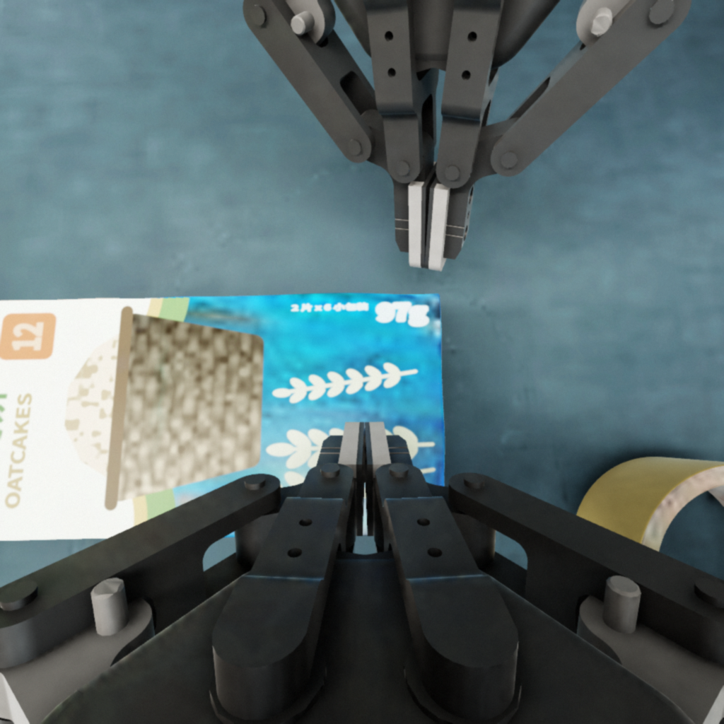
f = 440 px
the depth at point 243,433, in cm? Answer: 17.6 centimetres
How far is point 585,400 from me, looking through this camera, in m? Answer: 0.229 metres
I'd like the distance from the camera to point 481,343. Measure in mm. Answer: 234 millimetres
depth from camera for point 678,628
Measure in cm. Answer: 7.0 centimetres
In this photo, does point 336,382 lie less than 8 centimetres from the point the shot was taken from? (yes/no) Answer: no
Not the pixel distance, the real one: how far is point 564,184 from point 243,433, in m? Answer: 0.218 metres
